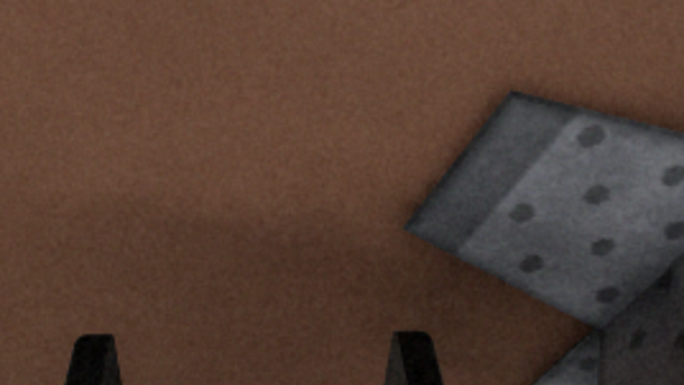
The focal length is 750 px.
How much further from the lens than the spot at (527, 54) is the spot at (192, 253)?
=> about 1.4 in
Is the spot at (646, 370) less than 4 in from the camera?
=> nope
I'd like the distance from the camera to the spot at (463, 294).
=> about 11.8 in
Verify: the spot at (327, 332) has smaller depth from the camera than the spot at (475, 80).
=> nope
